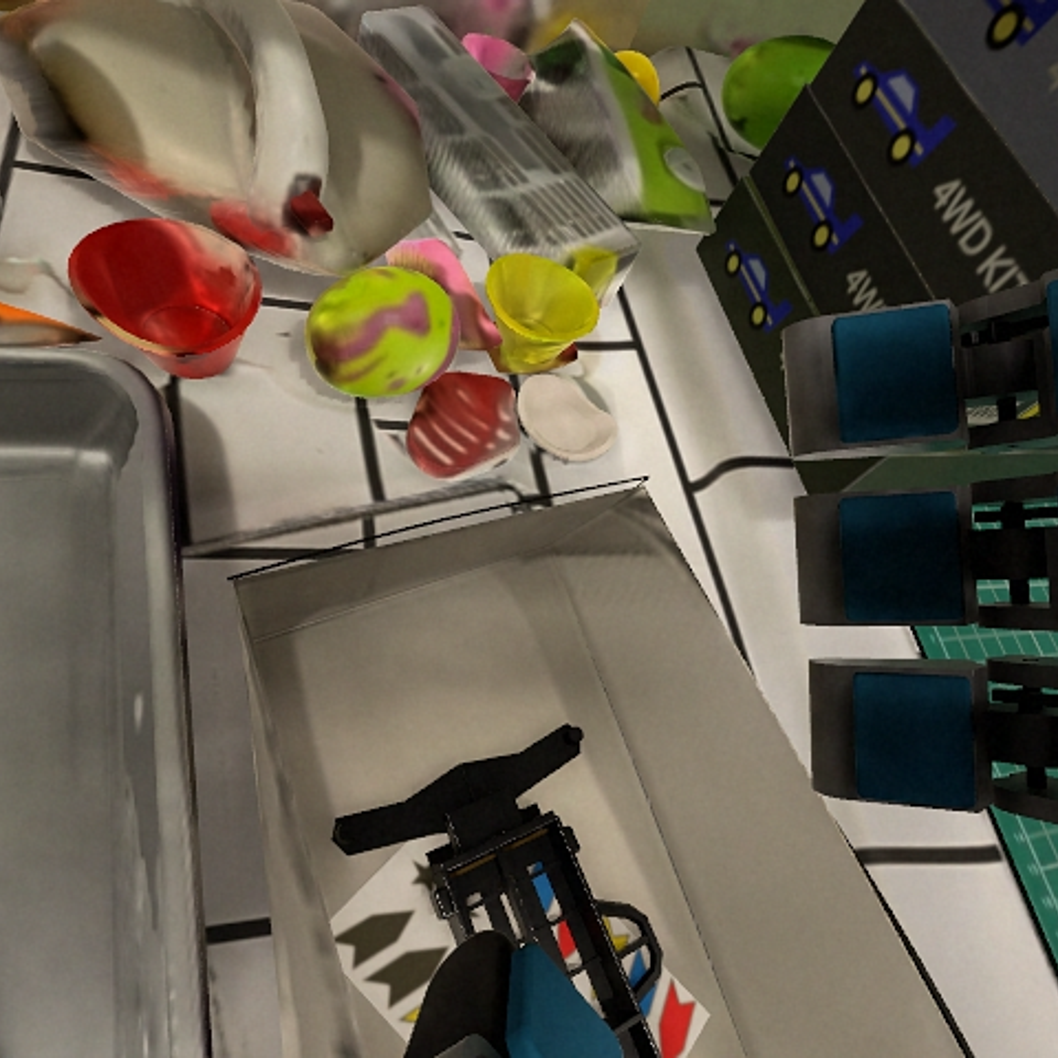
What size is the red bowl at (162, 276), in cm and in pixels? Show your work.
Actual size ≈ 6.3 cm
Edge pixels: (76, 244), (246, 329)
Size in pixels = √((246 − 76)² + (329 − 244)²) = 190 px
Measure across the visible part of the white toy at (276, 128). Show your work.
Actual size ≈ 17.0 cm
Edge pixels: (8, 11), (429, 195)
Size in pixels = √((429 − 8)² + (195 − 11)²) = 459 px
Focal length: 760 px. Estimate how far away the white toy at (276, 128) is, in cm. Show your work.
Distance = focal length × actual size ÷ size in pixels = 760 × 17.0 ÷ 459 = 28.1 cm
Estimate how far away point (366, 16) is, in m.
0.352
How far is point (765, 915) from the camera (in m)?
0.230
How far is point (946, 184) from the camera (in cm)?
23.8
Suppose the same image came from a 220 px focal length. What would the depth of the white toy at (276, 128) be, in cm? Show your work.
Distance = focal length × actual size ÷ size in pixels = 220 × 17.0 ÷ 459 = 8.1 cm
